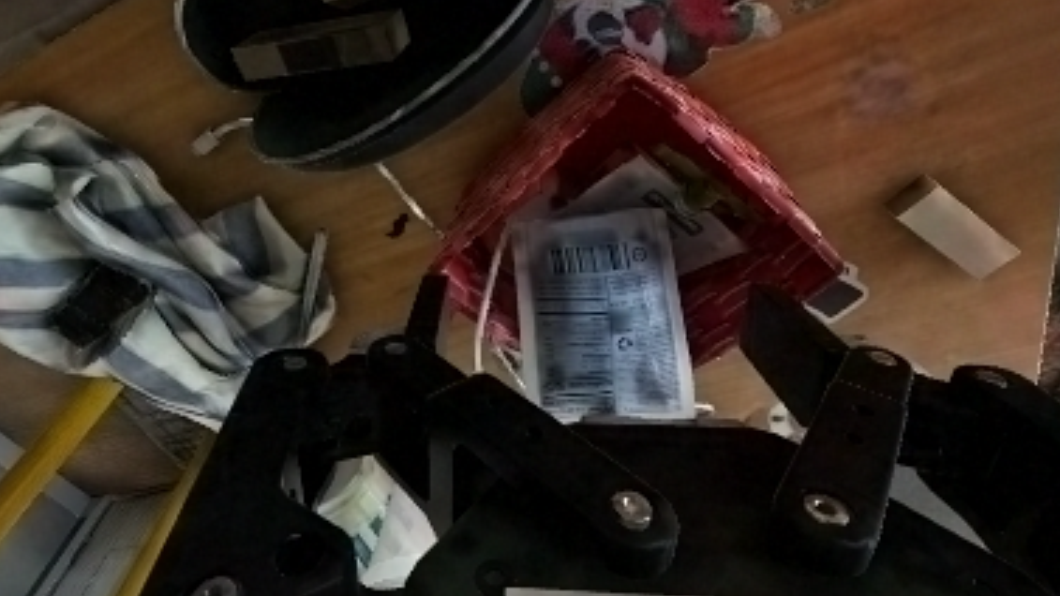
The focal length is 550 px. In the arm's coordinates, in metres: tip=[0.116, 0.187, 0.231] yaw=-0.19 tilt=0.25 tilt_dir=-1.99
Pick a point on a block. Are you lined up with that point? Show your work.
Block: pixel (274, 49)
Going straight down, the gripper lands at: (567, 117)
Error right in the picture ≈ -0.133 m
Error up in the picture ≈ 0.036 m
Picture right, in the arm's axes = (cos(yaw), sin(yaw)) = (cos(-0.19), sin(-0.19)) = (0.982, -0.189)
Picture up, in the arm's axes = (-sin(yaw), cos(yaw)) = (0.189, 0.982)
Move = error right × picture right + error up × picture up = -0.133 × (0.982, -0.189) + 0.036 × (0.189, 0.982) = (-0.124, 0.060) m
Goal = tip + move = (0.116, 0.187) + (-0.124, 0.060) = (-0.008, 0.247) m
Length of the move = √((-0.124)² + 0.060²) = 0.138 m
Lined up (within 0.02 m)? 0.138 ≥ 0.02, so no
